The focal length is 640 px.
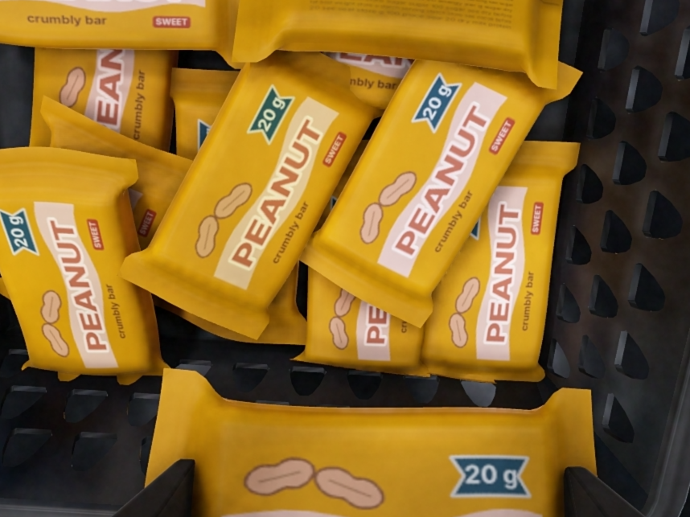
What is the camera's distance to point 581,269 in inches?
6.50

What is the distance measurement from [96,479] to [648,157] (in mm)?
145

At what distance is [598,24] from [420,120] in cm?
5.2

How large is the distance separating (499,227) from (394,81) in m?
0.047

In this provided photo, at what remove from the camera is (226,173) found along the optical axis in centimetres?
15.0

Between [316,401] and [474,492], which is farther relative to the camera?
[316,401]

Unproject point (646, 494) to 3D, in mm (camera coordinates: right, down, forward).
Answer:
(66, 52, 139)

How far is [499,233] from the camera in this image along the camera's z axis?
16.9 centimetres

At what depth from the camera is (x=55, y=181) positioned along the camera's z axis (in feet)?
0.480

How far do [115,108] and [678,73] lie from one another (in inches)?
5.13

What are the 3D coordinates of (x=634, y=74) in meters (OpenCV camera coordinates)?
(0.066, -0.042, 0.143)

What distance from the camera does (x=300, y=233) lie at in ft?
0.527

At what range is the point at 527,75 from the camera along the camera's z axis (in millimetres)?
149

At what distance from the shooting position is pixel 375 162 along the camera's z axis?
6.02 inches

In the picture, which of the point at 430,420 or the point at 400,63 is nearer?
the point at 430,420

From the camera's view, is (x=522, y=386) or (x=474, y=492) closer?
(x=474, y=492)

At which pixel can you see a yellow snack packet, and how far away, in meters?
(392,267), 0.159 meters

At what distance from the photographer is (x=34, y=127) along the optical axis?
0.543ft
